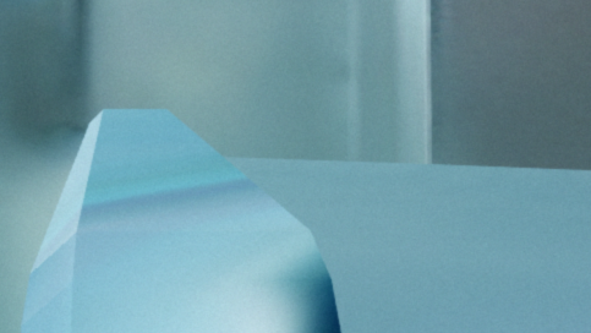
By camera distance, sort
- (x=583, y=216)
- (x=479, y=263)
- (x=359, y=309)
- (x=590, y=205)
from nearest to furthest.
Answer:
(x=359, y=309) < (x=479, y=263) < (x=583, y=216) < (x=590, y=205)

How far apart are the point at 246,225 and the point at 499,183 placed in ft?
0.821

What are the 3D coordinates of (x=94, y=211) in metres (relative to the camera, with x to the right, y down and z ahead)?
(-0.019, 0.004, 0.133)

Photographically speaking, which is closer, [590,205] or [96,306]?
[96,306]

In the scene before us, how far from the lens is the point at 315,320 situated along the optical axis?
0.104 meters

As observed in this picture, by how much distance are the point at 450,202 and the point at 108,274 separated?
203 mm

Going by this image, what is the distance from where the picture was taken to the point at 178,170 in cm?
18.4

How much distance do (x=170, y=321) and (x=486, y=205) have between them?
0.674 ft

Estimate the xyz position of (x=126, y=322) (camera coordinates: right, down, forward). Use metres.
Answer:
(-0.012, 0.011, 0.102)

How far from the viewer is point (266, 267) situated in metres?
0.110

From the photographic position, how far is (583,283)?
193mm

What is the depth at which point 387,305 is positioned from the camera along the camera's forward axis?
0.168 meters

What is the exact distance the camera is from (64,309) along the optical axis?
104 millimetres

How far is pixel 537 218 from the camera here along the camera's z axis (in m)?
0.278

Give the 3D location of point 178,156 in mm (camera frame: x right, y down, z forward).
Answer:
(-17, -2, 213)

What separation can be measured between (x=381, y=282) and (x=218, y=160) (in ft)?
0.103

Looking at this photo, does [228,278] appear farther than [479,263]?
No

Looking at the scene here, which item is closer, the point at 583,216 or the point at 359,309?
the point at 359,309

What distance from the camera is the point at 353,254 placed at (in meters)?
0.213

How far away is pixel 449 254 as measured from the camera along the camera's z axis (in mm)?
218

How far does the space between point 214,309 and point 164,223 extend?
0.068ft

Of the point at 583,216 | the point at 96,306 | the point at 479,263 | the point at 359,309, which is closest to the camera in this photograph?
the point at 96,306
